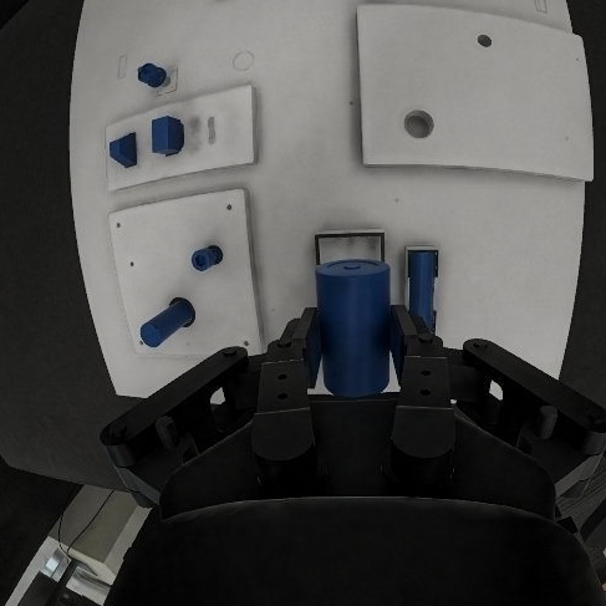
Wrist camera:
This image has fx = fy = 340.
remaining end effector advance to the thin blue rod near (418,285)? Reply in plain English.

About 4.9cm, forward only.

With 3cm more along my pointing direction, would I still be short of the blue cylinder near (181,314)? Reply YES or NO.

YES.

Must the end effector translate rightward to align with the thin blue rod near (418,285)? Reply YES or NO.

YES.

